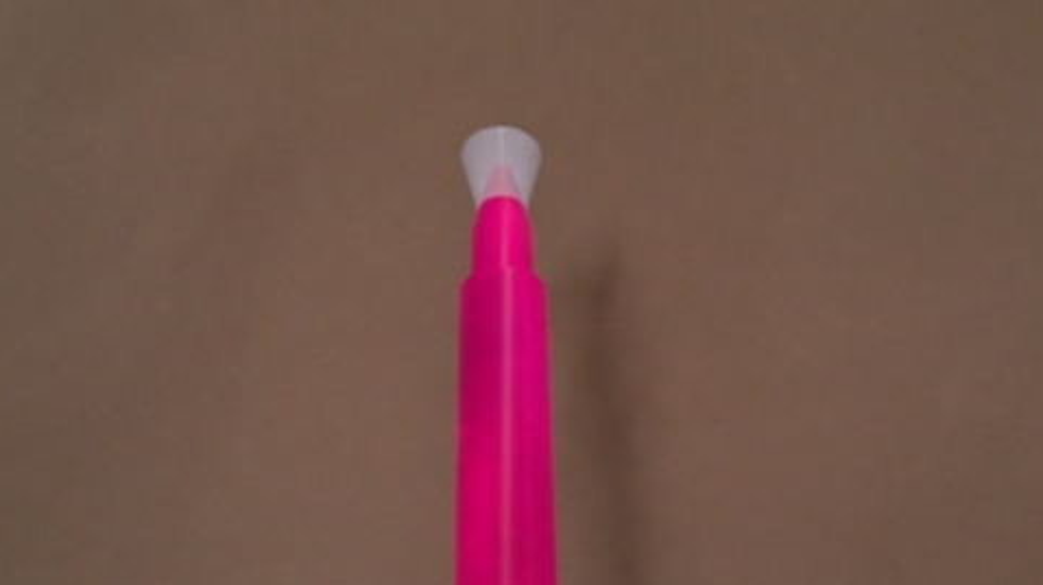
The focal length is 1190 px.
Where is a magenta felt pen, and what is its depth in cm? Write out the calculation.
Position in the image: (516, 372)
Opposite edges: (456, 456), (554, 456)
Apparent size = 554 - 456 = 98 px
Actual size ≈ 1.5 cm
Distance from the camera = focal length × actual size / apparent size = 1190 × 1.5 / 98 = 18.2 cm
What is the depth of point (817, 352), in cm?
26.7
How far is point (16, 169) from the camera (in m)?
0.295
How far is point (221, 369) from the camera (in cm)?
26.8
